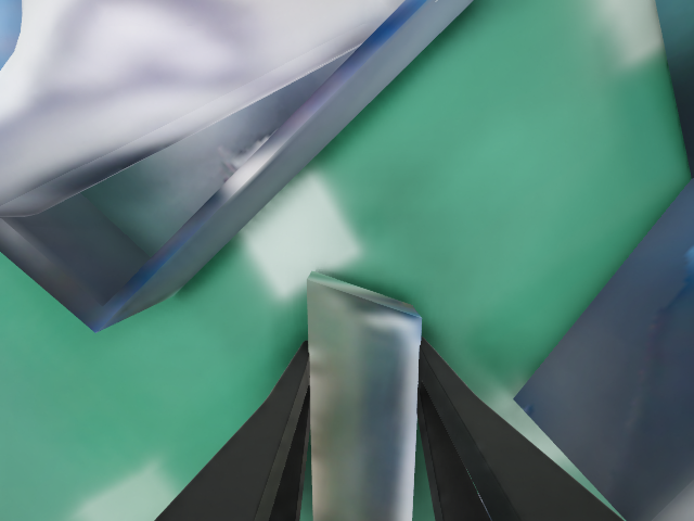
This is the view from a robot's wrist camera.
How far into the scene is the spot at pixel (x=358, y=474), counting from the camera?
107 mm

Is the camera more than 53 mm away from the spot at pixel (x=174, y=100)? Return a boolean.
true

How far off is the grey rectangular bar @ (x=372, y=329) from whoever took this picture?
98 mm

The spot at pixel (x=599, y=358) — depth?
101 mm

